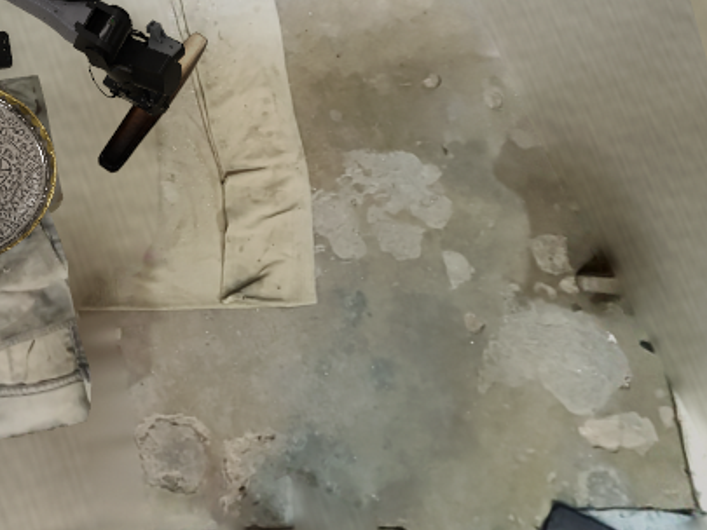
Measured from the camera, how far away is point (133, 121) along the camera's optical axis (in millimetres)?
2074

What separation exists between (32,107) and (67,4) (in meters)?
0.202

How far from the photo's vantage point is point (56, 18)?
182.1cm

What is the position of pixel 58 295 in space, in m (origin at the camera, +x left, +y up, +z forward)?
(0.454, -0.047, 1.871)

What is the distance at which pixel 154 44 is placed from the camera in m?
2.022

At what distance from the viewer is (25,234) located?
1845mm

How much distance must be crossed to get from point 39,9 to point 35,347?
510mm

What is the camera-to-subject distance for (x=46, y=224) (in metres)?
1.883

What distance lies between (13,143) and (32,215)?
0.411 feet

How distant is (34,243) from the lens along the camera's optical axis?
6.130 feet

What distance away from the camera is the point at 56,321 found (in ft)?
6.123

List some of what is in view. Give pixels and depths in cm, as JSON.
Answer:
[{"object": "long tapered wooden bar", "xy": [112, 154], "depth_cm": 205.3}]

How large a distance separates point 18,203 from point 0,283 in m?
0.129

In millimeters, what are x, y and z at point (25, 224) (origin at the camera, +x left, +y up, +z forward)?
(505, 63, 1872)

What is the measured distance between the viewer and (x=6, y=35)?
2.237 metres
